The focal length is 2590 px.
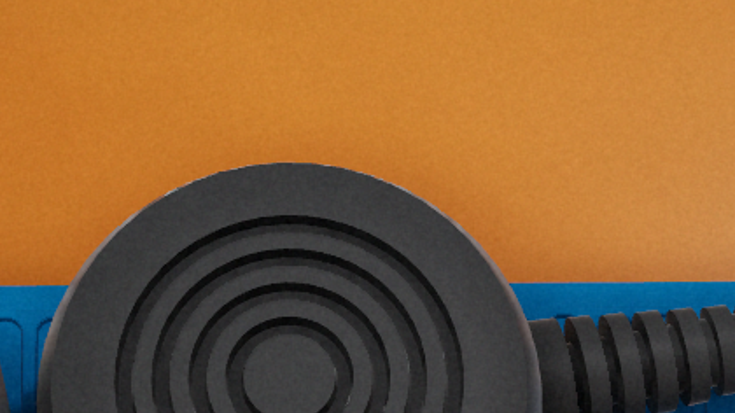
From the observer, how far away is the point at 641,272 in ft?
1.08

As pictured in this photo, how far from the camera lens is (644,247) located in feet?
1.08

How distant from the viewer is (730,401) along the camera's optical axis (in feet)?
1.04

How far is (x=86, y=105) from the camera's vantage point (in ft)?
1.10

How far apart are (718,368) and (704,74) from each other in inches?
2.13

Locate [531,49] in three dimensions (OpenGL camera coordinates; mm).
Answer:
(21, 21, -341)

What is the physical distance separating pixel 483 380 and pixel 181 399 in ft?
0.11

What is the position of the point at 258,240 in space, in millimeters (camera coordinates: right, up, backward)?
(-12, -4, -287)

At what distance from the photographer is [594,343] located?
11.65 inches

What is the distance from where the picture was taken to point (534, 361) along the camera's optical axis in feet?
0.94

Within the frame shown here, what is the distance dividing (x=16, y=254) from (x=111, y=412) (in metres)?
0.05

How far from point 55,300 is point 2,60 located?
36 mm

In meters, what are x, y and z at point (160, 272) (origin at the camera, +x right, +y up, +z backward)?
(-0.023, -0.007, -0.286)

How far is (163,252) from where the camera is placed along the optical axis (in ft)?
0.94

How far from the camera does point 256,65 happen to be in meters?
0.34

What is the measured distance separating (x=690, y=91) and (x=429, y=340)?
2.84 inches

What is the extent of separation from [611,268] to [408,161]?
29 mm

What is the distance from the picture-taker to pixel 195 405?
0.28 m
